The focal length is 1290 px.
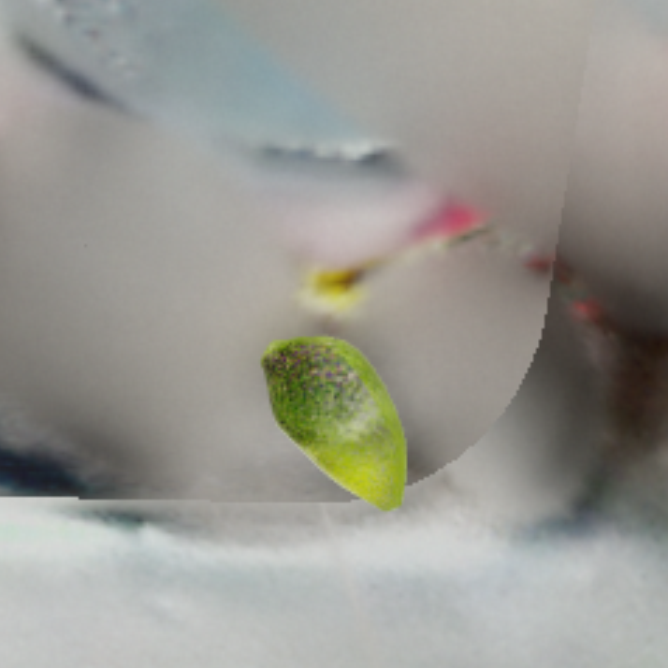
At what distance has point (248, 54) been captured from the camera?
25.1cm

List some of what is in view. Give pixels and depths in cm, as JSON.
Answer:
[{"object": "lime wedge", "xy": [363, 413], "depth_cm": 25.2}]

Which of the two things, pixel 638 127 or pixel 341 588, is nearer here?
pixel 638 127

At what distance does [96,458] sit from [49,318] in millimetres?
32

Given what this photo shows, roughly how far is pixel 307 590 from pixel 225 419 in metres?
0.043

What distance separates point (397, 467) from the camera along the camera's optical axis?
255mm

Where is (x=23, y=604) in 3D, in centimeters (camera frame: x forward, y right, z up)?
(27.1, -6.7, -5.9)

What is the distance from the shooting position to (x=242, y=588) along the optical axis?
0.910ft

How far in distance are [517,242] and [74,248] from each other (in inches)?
3.51

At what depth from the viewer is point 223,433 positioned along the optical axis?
0.271 metres

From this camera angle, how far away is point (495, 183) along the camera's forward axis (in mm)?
261

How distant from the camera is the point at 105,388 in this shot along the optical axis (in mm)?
266

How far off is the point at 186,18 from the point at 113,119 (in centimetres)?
2.4

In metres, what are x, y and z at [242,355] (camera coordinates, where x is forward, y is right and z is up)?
(0.267, -0.019, -0.004)

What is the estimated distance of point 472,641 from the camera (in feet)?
0.912

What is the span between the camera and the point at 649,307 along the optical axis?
0.873ft
